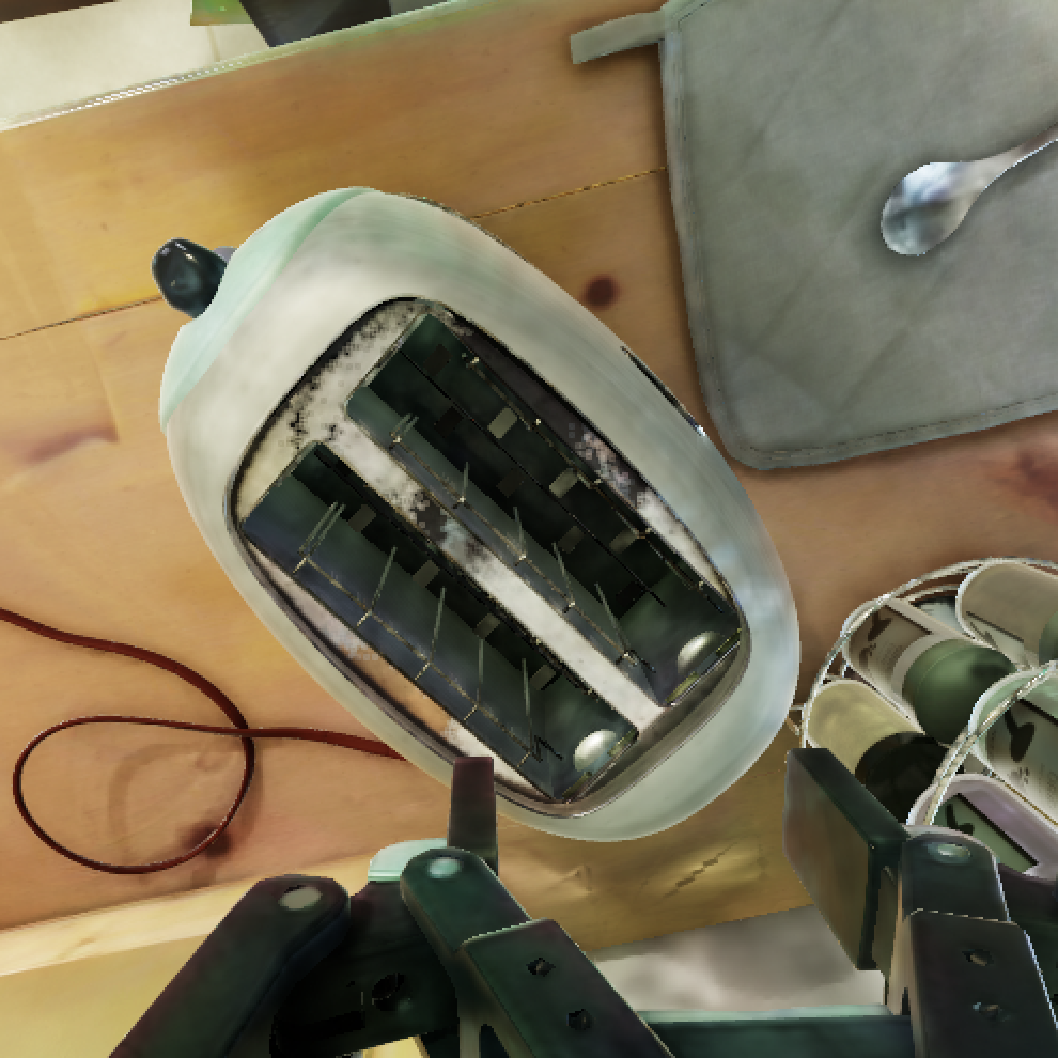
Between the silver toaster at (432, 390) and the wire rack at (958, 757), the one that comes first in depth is the wire rack.
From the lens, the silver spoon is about 40.4 cm away.
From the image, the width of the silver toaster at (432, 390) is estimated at 14.4 cm.
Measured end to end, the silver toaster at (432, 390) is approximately 24.0 cm.
